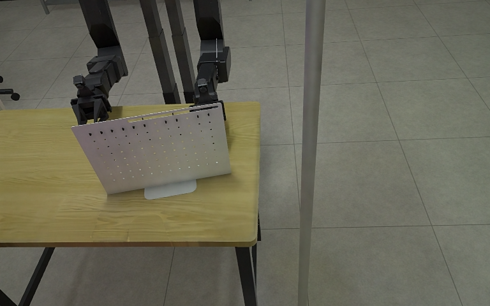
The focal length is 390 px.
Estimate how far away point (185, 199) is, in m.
1.08
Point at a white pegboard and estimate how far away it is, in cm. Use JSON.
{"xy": [170, 174], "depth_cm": 109.5}
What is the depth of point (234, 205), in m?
1.05
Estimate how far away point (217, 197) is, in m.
1.07
